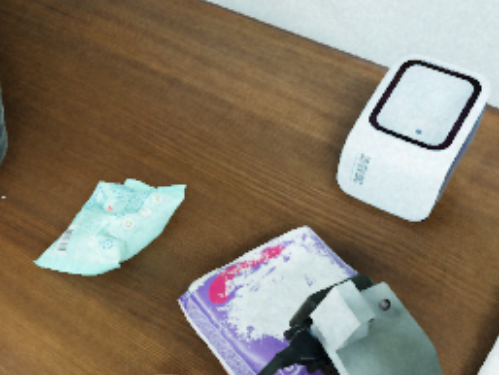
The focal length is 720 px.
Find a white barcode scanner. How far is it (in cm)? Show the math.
Pixel: (408, 146)
Endpoints: (376, 205), (447, 64)
Size in pixels = √((447 − 376)² + (205 − 64)²) = 158 px
Real size ≈ 13.6 cm
Depth = focal length × real size / size in pixels = 720 × 13.6 / 158 = 62.0 cm
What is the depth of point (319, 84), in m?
0.768
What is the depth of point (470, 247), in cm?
61.1
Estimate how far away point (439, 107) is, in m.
0.645
